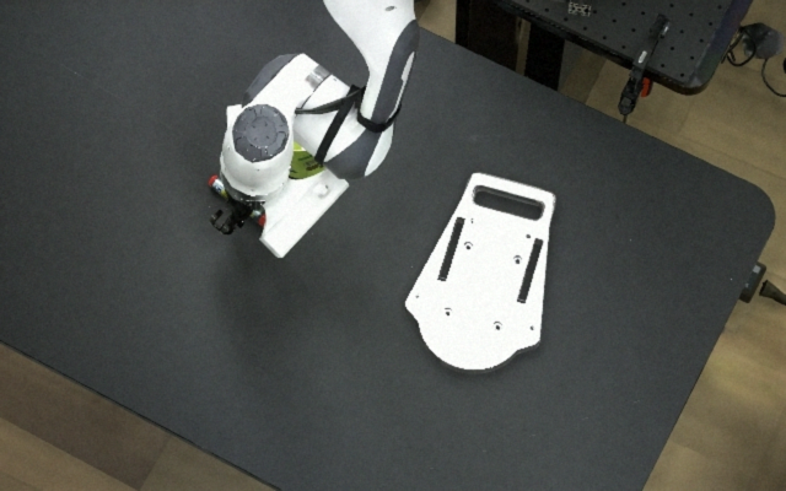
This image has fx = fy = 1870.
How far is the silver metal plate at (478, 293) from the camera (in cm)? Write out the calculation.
Real size ≈ 16.6 cm
Edges: (423, 267), (545, 281)
Apparent size = √((545 - 423)² + (281 - 267)²) = 123 px
Depth = focal length · real size / apparent size = 1870 · 16.6 / 123 = 252.4 cm
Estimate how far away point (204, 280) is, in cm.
257.9
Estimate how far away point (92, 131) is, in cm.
266.5
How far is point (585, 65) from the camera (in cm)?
353.6
